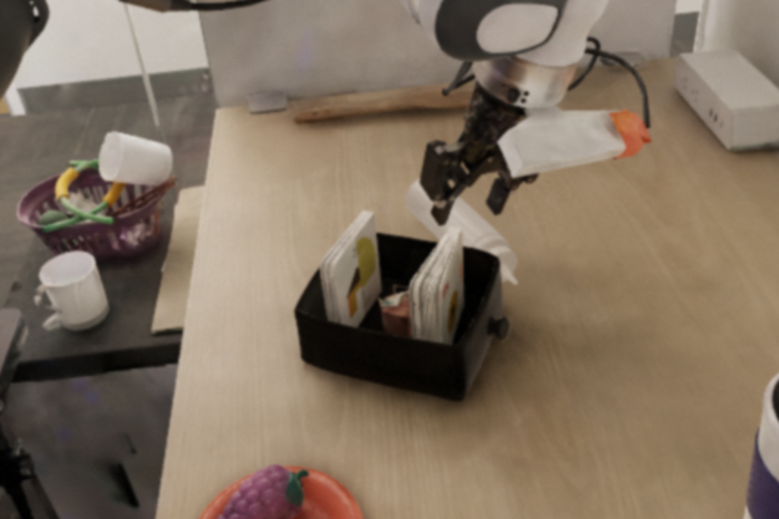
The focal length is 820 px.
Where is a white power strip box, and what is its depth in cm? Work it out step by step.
Position in the image: (744, 106)
Endpoints: (708, 126), (760, 72)
Size in the image = sqrt((760 - 708)^2 + (126 - 72)^2) = 75 px
Physical size ≈ 9.8 cm
Distance = focal length * physical size / size in the image = 820 * 9.8 / 75 = 107.1 cm
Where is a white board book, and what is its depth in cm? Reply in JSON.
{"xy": [440, 279], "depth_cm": 70.9}
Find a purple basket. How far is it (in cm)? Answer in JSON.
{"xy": [106, 239], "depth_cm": 119.1}
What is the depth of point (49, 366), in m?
1.071
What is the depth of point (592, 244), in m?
0.899
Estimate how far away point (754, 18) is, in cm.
111.8
